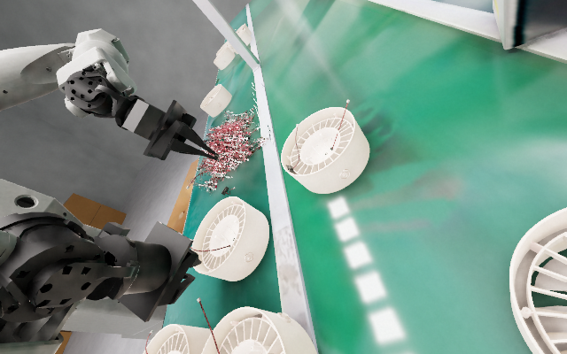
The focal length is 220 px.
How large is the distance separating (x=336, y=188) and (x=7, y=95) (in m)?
0.797

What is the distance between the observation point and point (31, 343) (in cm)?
16.2

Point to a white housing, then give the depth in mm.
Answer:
(230, 237), 427 mm

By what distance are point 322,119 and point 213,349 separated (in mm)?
392

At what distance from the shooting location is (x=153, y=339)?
1.141ft

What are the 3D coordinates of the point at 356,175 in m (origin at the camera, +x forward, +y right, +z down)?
(0.348, 0.116, -0.002)

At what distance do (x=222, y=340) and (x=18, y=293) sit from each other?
0.731 ft

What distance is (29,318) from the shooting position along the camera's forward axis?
0.158 m

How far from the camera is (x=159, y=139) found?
14.23 inches

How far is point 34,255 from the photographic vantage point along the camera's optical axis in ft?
0.491

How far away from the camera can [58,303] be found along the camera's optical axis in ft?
0.537

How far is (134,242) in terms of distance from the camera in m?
0.237

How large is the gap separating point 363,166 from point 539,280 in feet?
0.705

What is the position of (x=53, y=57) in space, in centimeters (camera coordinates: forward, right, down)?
(58.6, -61.2, -31.9)

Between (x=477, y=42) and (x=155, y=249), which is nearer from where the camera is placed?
(x=155, y=249)

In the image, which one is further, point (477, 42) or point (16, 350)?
point (477, 42)

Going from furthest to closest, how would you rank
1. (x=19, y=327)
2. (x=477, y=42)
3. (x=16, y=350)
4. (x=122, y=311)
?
(x=122, y=311), (x=477, y=42), (x=19, y=327), (x=16, y=350)

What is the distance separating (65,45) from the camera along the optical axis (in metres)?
0.609
